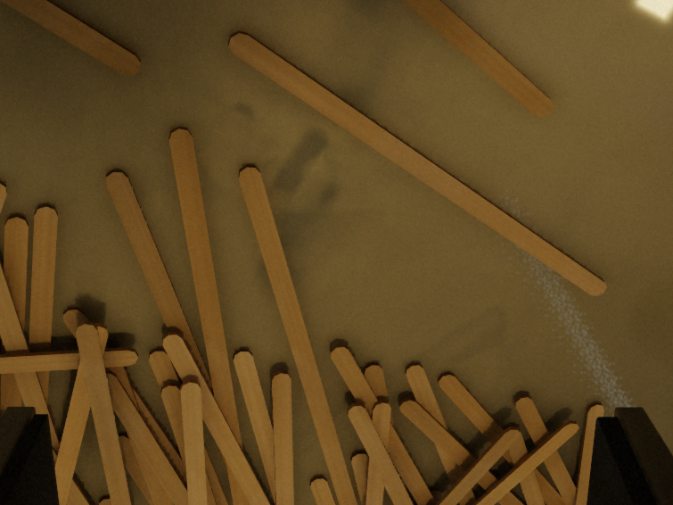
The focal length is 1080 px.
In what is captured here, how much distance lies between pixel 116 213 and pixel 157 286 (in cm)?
2.4

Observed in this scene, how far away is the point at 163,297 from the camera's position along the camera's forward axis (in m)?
0.29

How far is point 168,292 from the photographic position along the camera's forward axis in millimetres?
286

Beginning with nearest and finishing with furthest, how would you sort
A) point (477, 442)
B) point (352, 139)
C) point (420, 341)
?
point (352, 139)
point (420, 341)
point (477, 442)

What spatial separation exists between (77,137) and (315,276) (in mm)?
76

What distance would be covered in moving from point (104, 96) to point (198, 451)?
11.3cm

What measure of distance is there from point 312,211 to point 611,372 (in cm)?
12.0

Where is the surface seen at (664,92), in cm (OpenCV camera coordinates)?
(8.5, -4.2, 28.2)

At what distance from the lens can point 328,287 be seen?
0.978ft

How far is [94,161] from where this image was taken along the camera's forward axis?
26.1 cm

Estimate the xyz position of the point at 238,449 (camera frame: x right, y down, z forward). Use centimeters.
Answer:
(-2.9, 5.8, 32.1)

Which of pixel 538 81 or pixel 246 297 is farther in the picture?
pixel 246 297

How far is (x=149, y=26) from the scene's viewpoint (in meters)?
0.24

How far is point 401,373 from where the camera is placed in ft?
1.06

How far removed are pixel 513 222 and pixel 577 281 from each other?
32 mm

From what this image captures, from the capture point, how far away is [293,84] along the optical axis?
257 millimetres

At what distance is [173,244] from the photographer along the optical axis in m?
0.28

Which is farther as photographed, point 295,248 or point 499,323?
point 499,323

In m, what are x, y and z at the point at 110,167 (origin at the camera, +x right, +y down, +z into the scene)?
(-0.055, -0.021, 0.263)

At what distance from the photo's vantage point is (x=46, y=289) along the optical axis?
278mm

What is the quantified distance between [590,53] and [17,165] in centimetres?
14.3

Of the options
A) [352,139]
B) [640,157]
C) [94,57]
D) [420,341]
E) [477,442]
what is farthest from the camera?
[477,442]

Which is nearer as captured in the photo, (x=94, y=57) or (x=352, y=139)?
(x=94, y=57)
